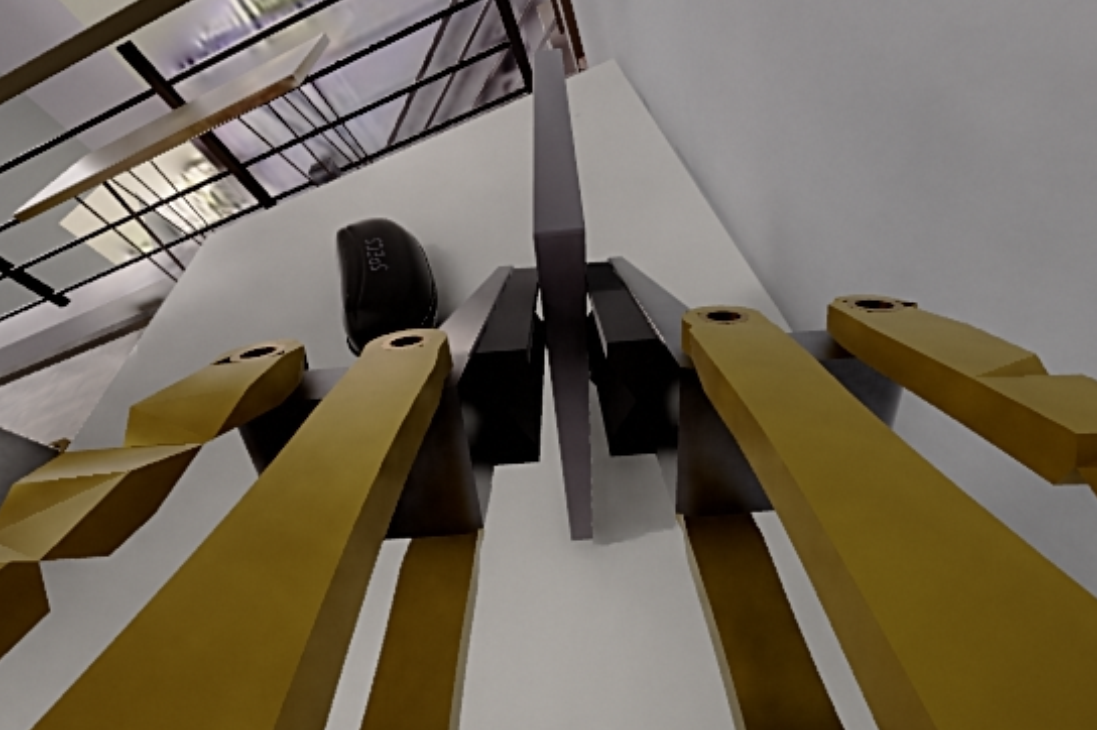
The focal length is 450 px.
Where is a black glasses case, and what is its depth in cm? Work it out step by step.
Location: (386, 279)
Edges: (338, 293), (431, 270)
Span in the image = √((431 - 338)² + (293 - 270)²) = 96 px
True span ≈ 6.8 cm
Depth = focal length · true span / span in the image = 450 · 6.8 / 96 = 31.9 cm
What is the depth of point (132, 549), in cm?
31.2
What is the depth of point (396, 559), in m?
0.241
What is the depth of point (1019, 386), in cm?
3.4
